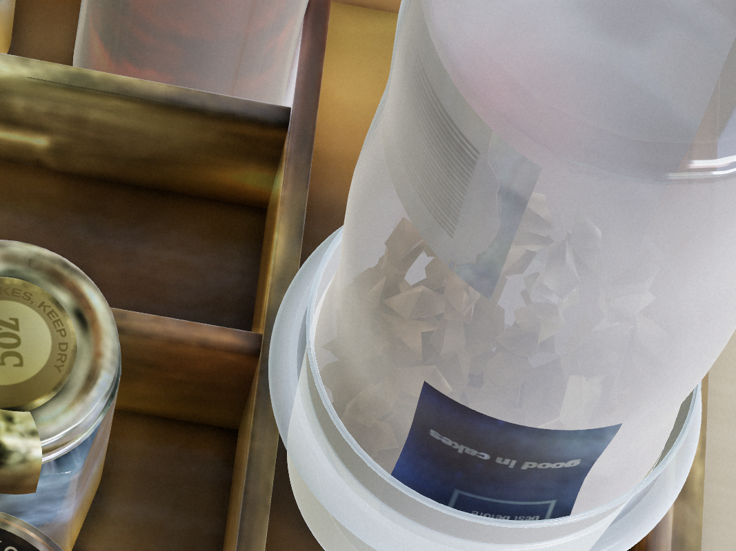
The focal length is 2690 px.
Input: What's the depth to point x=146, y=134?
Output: 63.4 cm.
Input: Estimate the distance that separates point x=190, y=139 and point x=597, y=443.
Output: 15.3 cm.
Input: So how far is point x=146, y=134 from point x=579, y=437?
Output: 16.0 cm.
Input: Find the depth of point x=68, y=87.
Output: 61.9 cm.
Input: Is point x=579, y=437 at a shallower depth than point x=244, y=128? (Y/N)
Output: Y.
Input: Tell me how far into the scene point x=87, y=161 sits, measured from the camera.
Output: 64.7 cm.
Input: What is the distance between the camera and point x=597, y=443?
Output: 52.6 cm.
